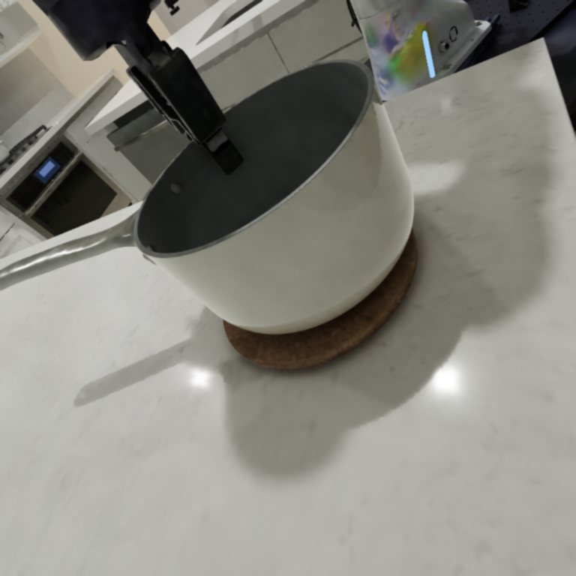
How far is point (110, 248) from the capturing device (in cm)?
32.6

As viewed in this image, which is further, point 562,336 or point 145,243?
point 145,243

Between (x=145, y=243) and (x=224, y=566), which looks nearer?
(x=224, y=566)

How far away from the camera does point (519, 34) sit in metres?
0.674

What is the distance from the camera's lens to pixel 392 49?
65.0cm

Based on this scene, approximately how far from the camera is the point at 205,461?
0.277 meters

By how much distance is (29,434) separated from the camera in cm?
42.4

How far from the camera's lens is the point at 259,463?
254 millimetres

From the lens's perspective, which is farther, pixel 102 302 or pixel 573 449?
pixel 102 302

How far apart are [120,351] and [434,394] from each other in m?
0.345

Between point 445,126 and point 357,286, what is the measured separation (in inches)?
8.78

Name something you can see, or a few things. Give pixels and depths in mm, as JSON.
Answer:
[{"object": "white pot", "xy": [315, 226], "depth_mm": 212}]

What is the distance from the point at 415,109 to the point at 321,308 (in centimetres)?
28.9

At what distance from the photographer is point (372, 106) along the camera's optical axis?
217 millimetres

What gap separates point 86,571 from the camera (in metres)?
0.274

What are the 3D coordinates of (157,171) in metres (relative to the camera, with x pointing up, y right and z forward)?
(0.608, -0.678, 1.992)

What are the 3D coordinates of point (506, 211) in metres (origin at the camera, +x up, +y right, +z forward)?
(0.055, 0.156, 0.273)

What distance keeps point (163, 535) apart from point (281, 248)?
210 millimetres
